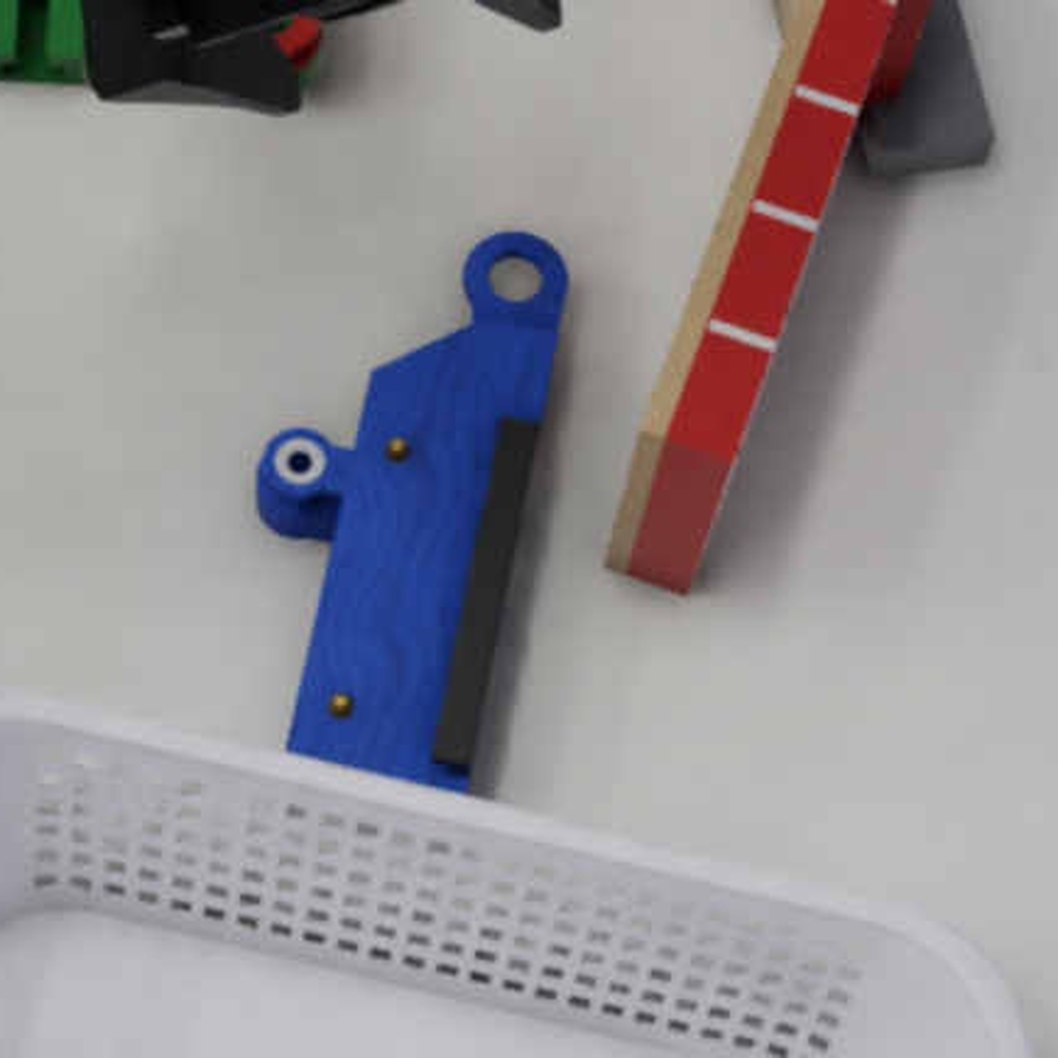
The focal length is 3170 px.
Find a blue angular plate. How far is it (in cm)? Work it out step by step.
Pixel: (395, 635)
Opposite edges: (257, 466), (521, 519)
Size in pixels = √((521 − 257)² + (519 − 466)²) = 269 px
Real size ≈ 8.8 cm
Distance = focal length × real size ÷ size in pixels = 3170 × 8.8 ÷ 269 = 103.7 cm
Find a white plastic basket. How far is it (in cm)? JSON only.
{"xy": [253, 993], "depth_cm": 98.2}
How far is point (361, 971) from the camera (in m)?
0.985
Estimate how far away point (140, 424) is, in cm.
105.9
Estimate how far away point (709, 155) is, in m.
1.127
